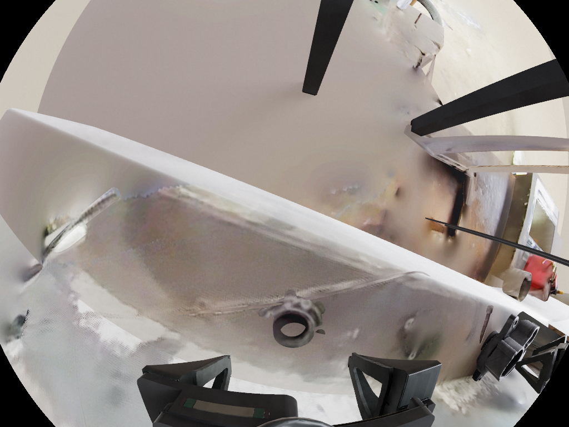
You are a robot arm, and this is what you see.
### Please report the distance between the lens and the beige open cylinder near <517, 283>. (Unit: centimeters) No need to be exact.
59 centimeters

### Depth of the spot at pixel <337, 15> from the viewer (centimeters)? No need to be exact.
28 centimeters

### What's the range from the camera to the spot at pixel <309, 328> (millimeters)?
215 millimeters

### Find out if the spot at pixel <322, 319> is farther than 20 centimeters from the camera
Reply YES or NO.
YES

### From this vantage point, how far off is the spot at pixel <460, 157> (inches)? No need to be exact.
29 inches

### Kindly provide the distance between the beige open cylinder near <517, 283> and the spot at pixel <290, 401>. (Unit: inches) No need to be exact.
52 inches

